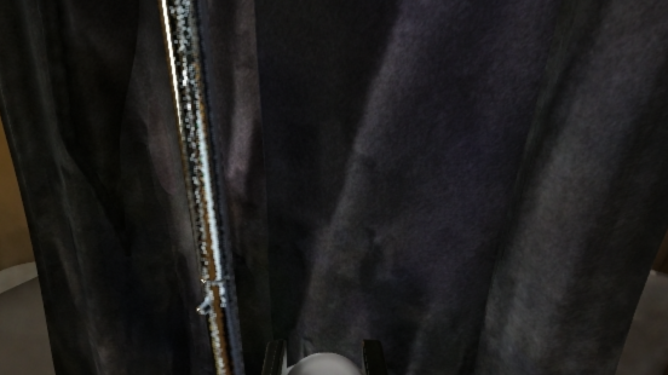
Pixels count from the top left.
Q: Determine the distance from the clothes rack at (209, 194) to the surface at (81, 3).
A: 15.2 centimetres
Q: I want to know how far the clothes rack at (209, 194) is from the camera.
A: 26.3 centimetres
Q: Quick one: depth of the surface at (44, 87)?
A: 36.7 centimetres
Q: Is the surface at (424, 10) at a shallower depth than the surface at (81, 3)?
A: yes
